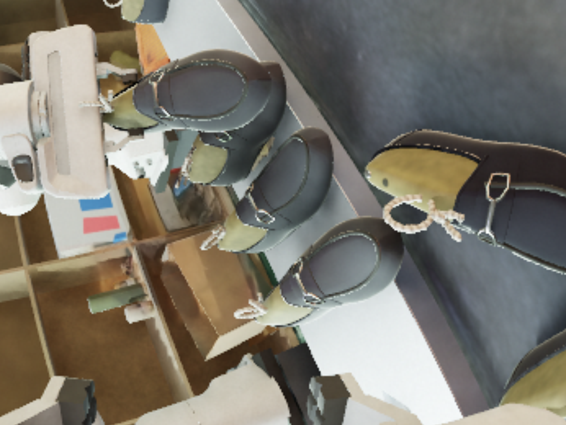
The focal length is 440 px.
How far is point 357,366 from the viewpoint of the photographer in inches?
20.46

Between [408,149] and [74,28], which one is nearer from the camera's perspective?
[408,149]

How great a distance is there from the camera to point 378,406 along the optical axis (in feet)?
0.43

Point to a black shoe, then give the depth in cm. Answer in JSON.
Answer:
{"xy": [494, 178], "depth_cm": 28.8}

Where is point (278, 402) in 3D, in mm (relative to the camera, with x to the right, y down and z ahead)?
(5, 310, 670)

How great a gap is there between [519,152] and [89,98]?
41.8 cm

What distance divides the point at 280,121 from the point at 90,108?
0.23m

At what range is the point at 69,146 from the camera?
427mm

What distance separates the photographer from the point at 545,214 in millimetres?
271

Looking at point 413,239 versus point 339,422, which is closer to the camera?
point 339,422

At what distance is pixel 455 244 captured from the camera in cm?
40.5

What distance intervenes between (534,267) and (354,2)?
31.5 cm

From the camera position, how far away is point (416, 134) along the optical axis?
14.57 inches

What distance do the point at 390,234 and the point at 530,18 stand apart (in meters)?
0.22

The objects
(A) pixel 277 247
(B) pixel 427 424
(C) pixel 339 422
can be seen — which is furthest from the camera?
(A) pixel 277 247

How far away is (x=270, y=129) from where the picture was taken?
530mm

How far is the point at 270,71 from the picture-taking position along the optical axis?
1.575 ft

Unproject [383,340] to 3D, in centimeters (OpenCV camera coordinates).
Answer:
(11.5, 14.3, 46.9)
